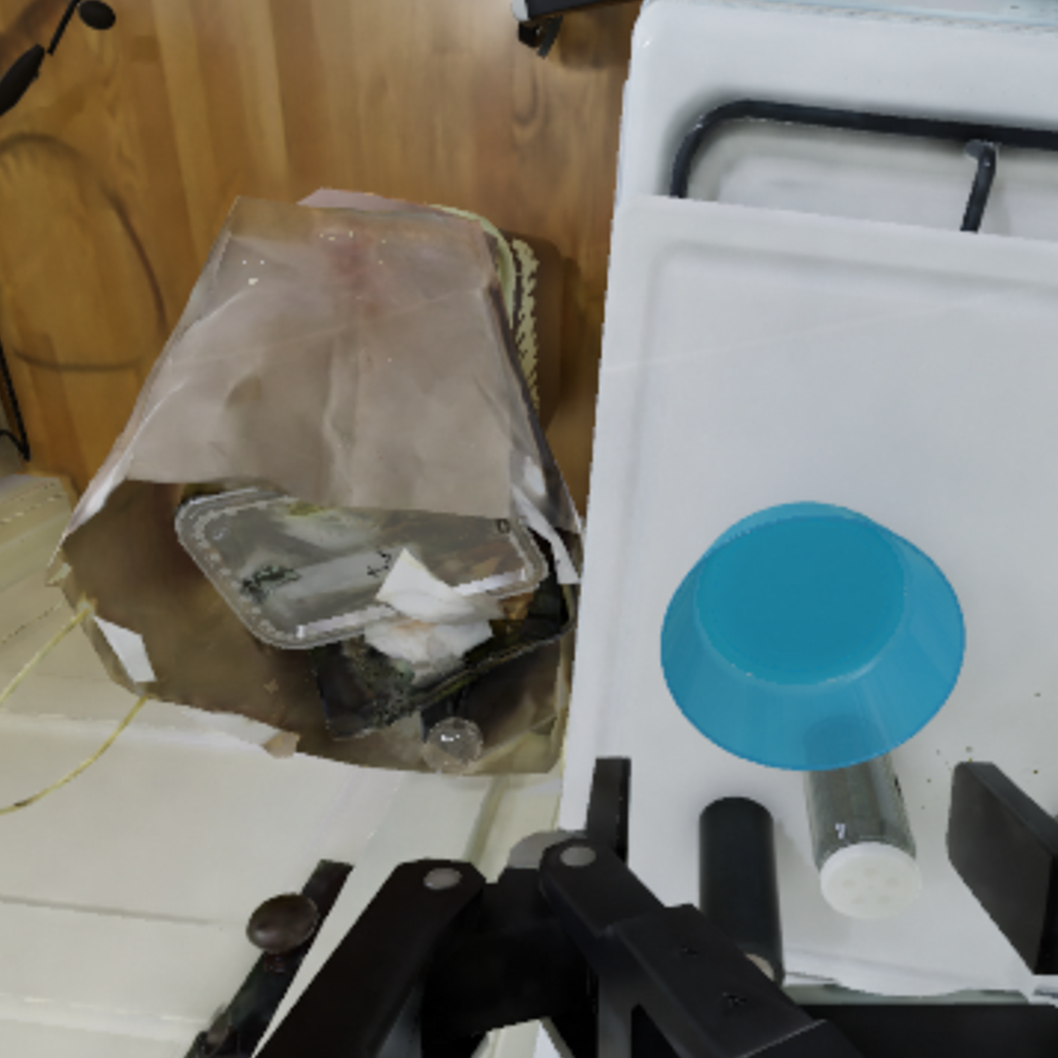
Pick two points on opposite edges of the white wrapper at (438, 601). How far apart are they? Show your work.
Real size ≈ 7.5 cm
Edge pixels: (388, 574), (475, 622)
Size in pixels = sqrt((475 - 388)^2 + (622 - 574)^2) = 99 px
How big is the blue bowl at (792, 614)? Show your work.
Real size ≈ 11.9 cm
Edge pixels: (699, 558), (924, 726)
Size in pixels = sqrt((924 - 699)^2 + (726 - 558)^2) = 281 px
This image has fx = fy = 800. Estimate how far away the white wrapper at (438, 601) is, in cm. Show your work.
Depth = focal length * real size / size in pixels = 800 * 7.5 / 99 = 60.6 cm
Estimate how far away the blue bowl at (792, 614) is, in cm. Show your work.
Depth = focal length * real size / size in pixels = 800 * 11.9 / 281 = 33.9 cm
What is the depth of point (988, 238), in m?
0.289
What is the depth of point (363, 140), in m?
1.162
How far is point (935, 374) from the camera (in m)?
0.312
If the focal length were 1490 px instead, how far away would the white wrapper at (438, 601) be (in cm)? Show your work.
Depth = focal length * real size / size in pixels = 1490 * 7.5 / 99 = 112.9 cm
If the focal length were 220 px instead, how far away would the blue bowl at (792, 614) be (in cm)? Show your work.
Depth = focal length * real size / size in pixels = 220 * 11.9 / 281 = 9.3 cm
